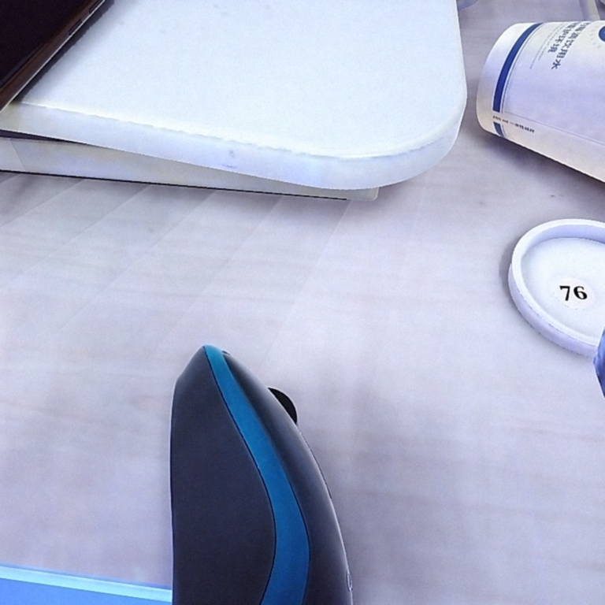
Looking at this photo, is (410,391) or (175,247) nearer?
(410,391)

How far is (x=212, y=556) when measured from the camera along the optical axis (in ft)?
0.384

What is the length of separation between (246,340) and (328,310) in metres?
0.035

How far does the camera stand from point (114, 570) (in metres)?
0.161

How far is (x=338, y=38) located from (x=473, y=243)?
0.105m

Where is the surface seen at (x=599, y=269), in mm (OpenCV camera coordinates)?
(125, -14, 230)

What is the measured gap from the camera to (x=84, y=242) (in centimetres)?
24.0

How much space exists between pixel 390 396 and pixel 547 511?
0.061 metres

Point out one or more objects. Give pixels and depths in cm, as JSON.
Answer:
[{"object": "computer mouse", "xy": [247, 436], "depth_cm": 12.7}]

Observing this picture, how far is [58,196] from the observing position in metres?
0.257

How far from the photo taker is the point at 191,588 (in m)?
0.114

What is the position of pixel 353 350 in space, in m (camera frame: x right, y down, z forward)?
(0.019, 0.018, 0.207)

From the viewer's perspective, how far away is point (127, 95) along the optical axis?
0.679 feet

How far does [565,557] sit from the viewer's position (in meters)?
0.164

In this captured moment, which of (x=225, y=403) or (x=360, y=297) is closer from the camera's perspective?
(x=225, y=403)

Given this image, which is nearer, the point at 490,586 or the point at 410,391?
the point at 490,586

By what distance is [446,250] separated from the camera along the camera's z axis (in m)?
0.238

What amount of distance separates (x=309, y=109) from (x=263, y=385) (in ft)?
0.354
